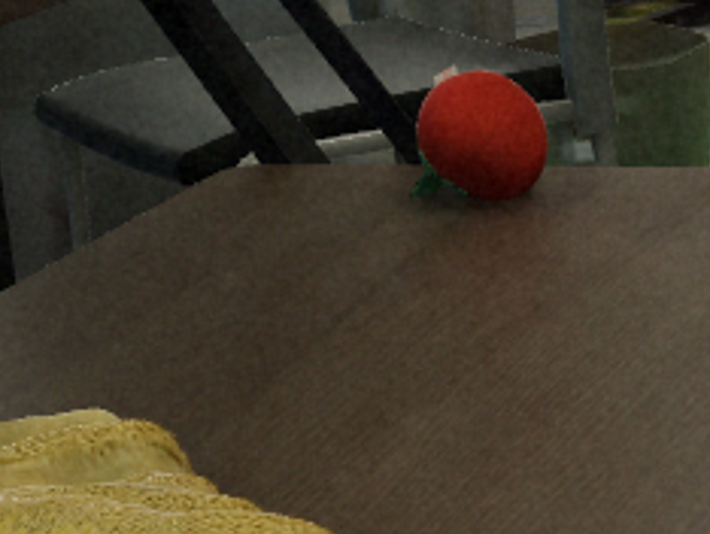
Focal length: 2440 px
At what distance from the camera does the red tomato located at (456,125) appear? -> ~983 mm.
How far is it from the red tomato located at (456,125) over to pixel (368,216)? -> ~52 mm.
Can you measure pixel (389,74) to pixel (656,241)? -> ~1678 mm.
